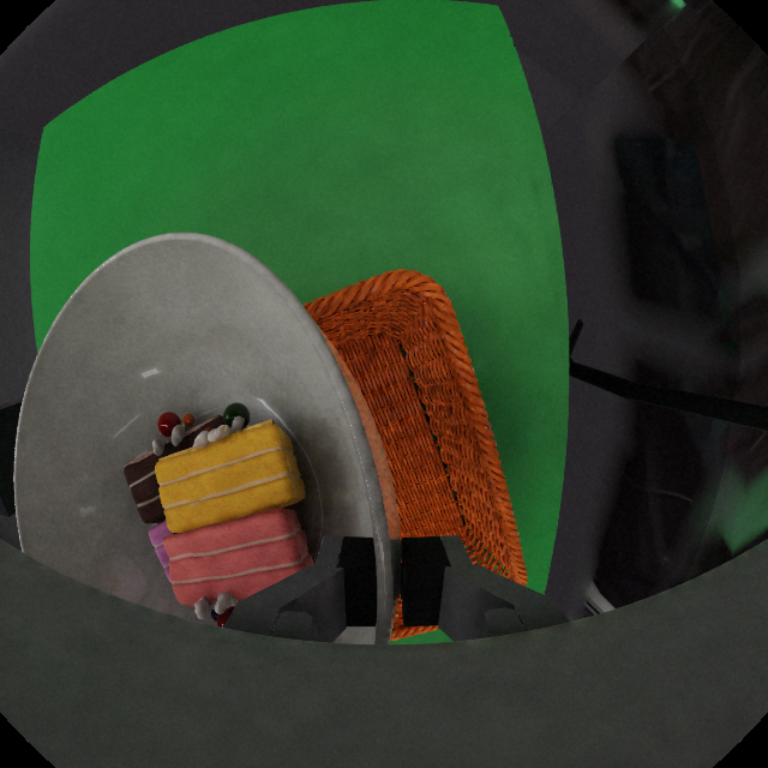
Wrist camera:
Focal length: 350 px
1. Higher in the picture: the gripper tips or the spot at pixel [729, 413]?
The spot at pixel [729, 413] is higher in the picture.
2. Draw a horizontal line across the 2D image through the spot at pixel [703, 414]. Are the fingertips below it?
Yes.
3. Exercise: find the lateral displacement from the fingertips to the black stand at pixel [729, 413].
Estimate: 36.4 centimetres to the right.
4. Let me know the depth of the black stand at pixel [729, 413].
About 23.7 centimetres.
